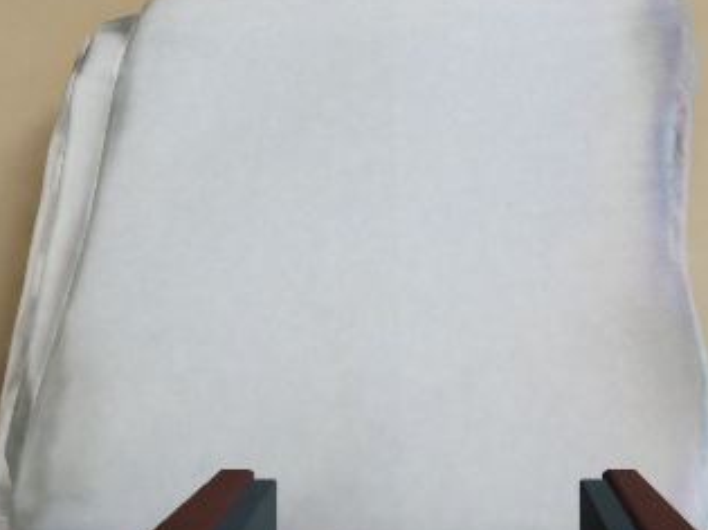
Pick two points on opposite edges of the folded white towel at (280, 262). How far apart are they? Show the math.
Real size ≈ 16.0 cm
Endpoints: (43, 268), (687, 253)
Size in pixels = √((687 − 43)² + (268 − 253)²) = 644 px
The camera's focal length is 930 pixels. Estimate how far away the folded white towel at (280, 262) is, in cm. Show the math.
Depth = focal length × real size ÷ size in pixels = 930 × 16.0 ÷ 644 = 23.1 cm
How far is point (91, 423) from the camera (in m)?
0.199
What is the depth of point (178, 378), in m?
0.203
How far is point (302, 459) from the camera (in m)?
0.196
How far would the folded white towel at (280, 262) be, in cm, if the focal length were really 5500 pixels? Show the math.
Depth = focal length × real size ÷ size in pixels = 5500 × 16.0 ÷ 644 = 136.6 cm
